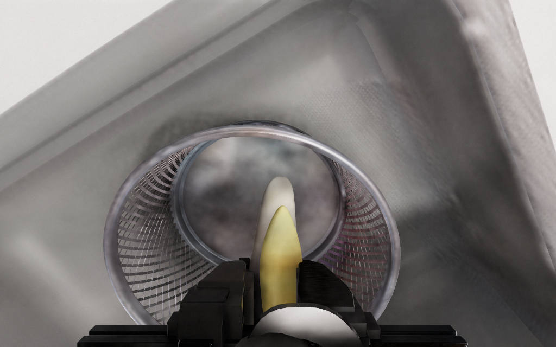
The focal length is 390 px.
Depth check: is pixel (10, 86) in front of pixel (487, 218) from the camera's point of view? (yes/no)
yes
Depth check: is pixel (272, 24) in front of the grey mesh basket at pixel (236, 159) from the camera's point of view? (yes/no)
yes
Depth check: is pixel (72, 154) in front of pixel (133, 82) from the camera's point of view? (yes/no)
no
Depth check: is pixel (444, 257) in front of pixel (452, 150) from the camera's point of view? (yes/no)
no
